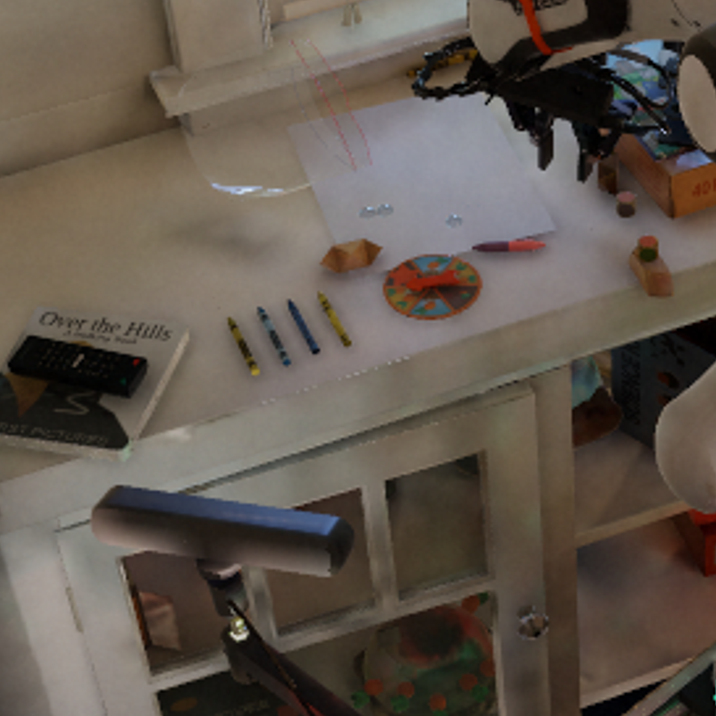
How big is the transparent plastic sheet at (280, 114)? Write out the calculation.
True size ≈ 17.5 cm
Opposite edges: (189, 146), (345, 93)
Size in the image = √((345 - 189)² + (146 - 93)²) = 165 px
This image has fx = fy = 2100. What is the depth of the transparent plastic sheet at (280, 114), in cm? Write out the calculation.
Depth = focal length · true size / size in the image = 2100 · 17.5 / 165 = 222.7 cm
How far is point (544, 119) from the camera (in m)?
2.029
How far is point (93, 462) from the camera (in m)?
1.955
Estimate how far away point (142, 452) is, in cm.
196.9
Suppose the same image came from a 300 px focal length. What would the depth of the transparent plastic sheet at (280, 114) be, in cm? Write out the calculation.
Depth = focal length · true size / size in the image = 300 · 17.5 / 165 = 31.8 cm
